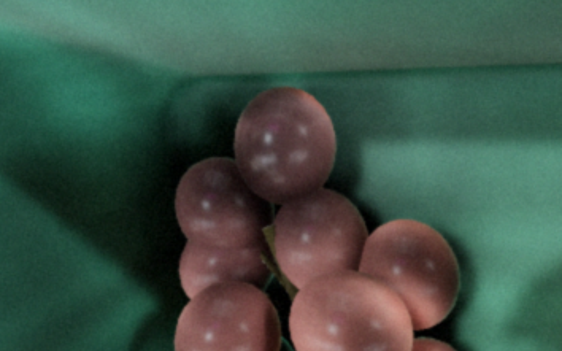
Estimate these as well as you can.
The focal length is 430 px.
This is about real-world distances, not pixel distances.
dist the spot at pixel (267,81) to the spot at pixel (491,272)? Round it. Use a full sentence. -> The real-world distance between the spot at pixel (267,81) and the spot at pixel (491,272) is approximately 3 inches.
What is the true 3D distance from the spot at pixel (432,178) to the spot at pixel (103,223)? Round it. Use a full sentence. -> The straight-line distance between the spot at pixel (432,178) and the spot at pixel (103,223) is 3 inches.
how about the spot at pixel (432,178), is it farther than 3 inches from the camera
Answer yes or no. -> yes
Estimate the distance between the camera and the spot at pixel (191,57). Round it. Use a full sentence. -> The camera sees the spot at pixel (191,57) at a depth of 4 inches.
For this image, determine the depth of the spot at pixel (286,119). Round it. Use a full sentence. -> Looking through the camera, the spot at pixel (286,119) is about 4 inches away.
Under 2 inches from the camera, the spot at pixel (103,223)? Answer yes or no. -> no
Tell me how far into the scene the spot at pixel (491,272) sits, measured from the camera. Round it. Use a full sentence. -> The depth at the spot at pixel (491,272) is 4 inches.
